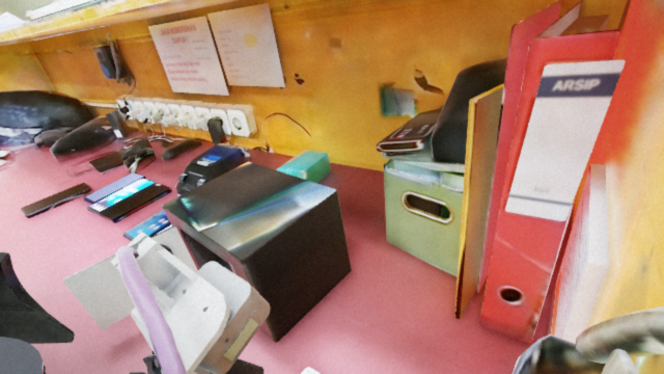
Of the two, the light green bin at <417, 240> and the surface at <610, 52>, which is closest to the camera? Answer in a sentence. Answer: Between the light green bin at <417, 240> and the surface at <610, 52>, the one that comes first in depth is the surface at <610, 52>.
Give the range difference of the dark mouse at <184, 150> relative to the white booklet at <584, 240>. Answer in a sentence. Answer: Along the optical axis, the dark mouse at <184, 150> is offset behind the white booklet at <584, 240> by 33.1 inches.
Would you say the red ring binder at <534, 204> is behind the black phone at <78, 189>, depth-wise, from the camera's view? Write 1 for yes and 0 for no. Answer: 0
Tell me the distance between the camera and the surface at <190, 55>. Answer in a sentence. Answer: The surface at <190, 55> is at a depth of 39.2 inches.
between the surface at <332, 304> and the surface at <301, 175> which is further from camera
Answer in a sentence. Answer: Comparing the surface at <332, 304> with the surface at <301, 175>, the object at greater depth is the surface at <301, 175>.
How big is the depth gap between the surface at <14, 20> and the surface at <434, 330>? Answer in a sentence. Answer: Seen from the camera, the surface at <14, 20> lies further off than the surface at <434, 330> by about 16.9 inches.
